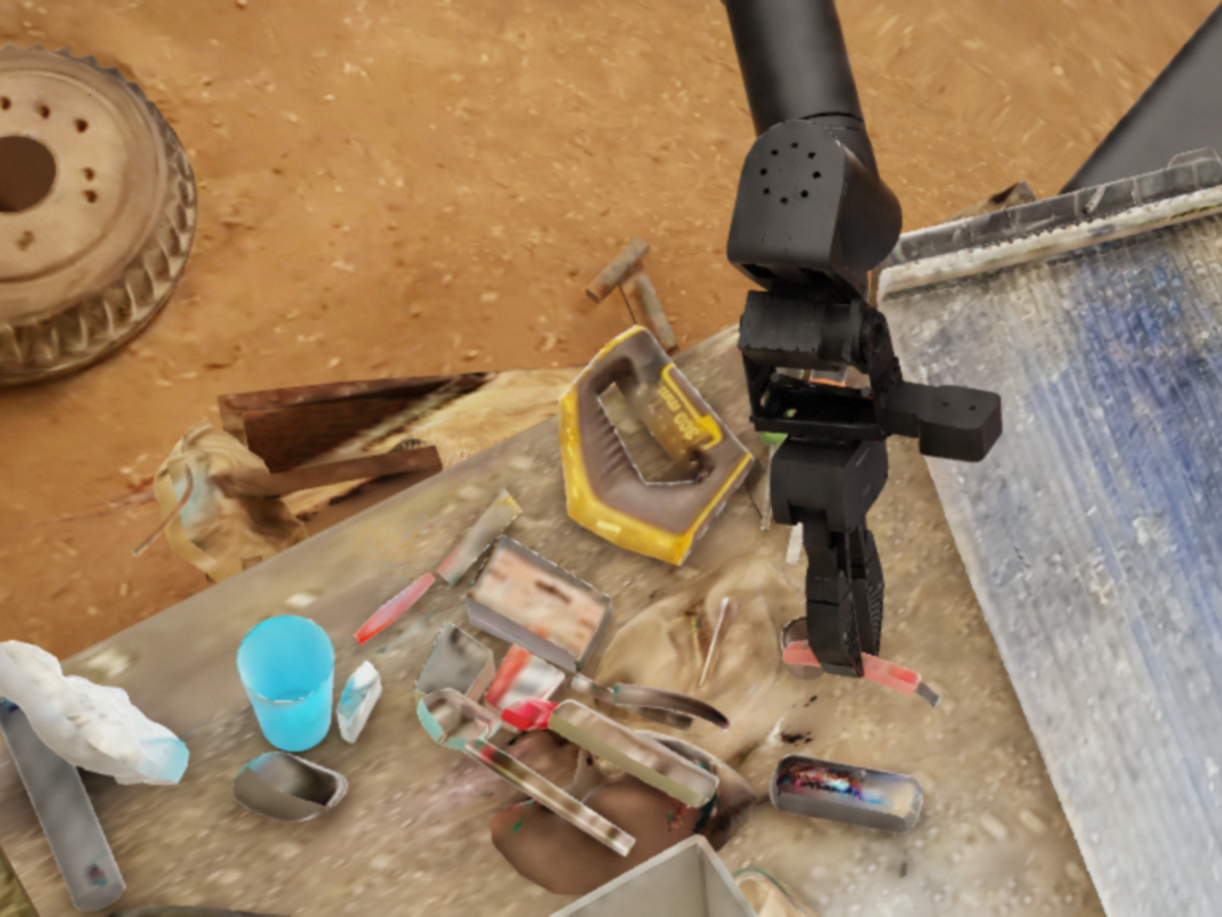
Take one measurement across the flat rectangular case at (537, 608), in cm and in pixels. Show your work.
Real span ~ 10.0 cm
Opposite edges: (477, 573), (597, 644)
Span in the image = sqrt((597 - 477)**2 + (644 - 573)**2) = 139 px
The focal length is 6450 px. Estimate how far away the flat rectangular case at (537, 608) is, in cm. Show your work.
Depth = focal length * real span / span in the image = 6450 * 10.0 / 139 = 464.0 cm
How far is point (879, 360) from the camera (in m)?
4.35
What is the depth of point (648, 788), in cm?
449.7
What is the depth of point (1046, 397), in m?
4.63
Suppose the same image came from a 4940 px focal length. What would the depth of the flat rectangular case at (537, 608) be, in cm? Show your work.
Depth = focal length * real span / span in the image = 4940 * 10.0 / 139 = 355.4 cm
